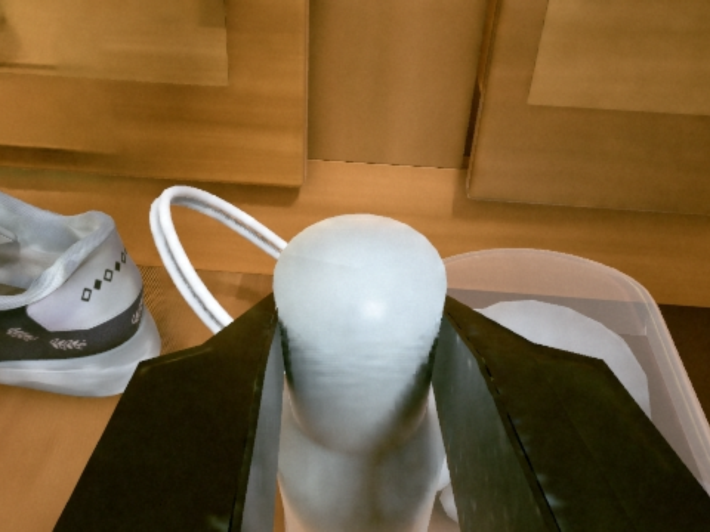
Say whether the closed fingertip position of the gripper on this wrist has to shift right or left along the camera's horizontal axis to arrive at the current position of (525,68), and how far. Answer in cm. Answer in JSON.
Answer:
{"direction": "right", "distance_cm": 10.0}

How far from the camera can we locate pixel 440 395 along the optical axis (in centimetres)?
8.7

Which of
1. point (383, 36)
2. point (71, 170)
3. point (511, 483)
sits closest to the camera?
point (511, 483)

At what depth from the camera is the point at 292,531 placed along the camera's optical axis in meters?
0.126

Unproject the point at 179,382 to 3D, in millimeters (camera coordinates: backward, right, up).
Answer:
(-62, -15, -10)

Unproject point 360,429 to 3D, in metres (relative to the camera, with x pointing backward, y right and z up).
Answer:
(-0.089, 0.001, -0.020)

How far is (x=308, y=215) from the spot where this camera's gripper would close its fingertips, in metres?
0.420

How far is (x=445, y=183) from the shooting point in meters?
0.498

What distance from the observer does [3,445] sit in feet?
1.349

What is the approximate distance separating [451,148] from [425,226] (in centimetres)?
6.5

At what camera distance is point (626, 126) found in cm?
44.2

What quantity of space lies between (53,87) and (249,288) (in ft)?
0.644

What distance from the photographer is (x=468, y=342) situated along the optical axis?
73 mm

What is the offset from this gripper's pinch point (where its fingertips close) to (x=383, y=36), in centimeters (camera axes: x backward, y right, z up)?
(-33.5, 1.8, 14.7)

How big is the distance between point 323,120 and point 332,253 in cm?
40.3

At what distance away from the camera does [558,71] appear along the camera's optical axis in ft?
1.386

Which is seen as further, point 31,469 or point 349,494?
point 31,469

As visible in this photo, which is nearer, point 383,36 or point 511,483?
point 511,483

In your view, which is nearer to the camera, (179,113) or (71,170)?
(179,113)

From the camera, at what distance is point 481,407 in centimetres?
6.5

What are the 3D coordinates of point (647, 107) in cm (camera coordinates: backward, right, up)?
(-43.3, 17.4, 9.5)

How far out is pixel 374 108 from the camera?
0.466 meters

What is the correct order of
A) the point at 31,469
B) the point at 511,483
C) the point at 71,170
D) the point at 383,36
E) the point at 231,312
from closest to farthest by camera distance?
the point at 511,483
the point at 31,469
the point at 383,36
the point at 71,170
the point at 231,312

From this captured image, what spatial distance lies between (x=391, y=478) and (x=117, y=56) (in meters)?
0.396

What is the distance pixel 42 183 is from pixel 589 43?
38.4cm

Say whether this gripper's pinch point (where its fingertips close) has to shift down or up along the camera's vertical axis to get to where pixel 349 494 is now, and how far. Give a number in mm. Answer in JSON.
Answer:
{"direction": "down", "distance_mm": 25}
